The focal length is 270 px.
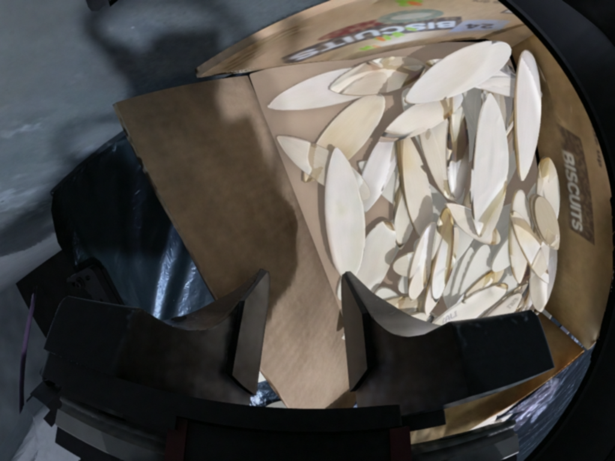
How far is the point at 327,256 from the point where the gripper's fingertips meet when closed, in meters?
0.088

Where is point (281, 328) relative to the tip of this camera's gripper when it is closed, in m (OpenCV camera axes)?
(-0.015, 0.045, 0.030)

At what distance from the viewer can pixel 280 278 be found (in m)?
0.181

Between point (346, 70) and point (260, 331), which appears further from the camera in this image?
point (346, 70)

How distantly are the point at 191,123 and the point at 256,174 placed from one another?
2.27 inches

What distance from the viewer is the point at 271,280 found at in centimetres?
17.4

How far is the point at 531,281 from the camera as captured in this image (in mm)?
204

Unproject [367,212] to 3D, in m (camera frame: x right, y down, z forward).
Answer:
(0.049, -0.015, 0.218)

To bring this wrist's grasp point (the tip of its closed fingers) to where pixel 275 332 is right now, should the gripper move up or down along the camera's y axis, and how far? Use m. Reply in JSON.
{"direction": "down", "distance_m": 0.047}

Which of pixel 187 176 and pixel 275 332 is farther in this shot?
pixel 275 332

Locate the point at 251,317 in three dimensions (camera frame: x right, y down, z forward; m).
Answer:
(-0.023, 0.036, 0.105)

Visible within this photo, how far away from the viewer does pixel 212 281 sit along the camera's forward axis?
0.135 meters

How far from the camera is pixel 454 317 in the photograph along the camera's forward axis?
0.211 meters

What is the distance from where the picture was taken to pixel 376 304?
9.4 cm

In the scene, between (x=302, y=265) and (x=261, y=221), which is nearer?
(x=261, y=221)

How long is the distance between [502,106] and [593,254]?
6.35 inches

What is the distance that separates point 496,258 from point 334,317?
0.156 meters

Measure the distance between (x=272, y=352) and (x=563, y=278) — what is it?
30.5cm

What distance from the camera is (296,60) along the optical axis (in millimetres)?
127

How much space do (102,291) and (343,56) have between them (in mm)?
324

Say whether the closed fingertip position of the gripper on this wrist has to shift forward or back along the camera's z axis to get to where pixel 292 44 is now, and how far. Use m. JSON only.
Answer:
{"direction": "back", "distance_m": 0.043}

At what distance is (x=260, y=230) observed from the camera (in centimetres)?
17.3

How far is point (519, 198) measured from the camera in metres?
0.173

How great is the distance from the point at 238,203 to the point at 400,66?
16.2cm

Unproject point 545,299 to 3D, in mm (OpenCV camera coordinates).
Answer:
(266, 78, 211)
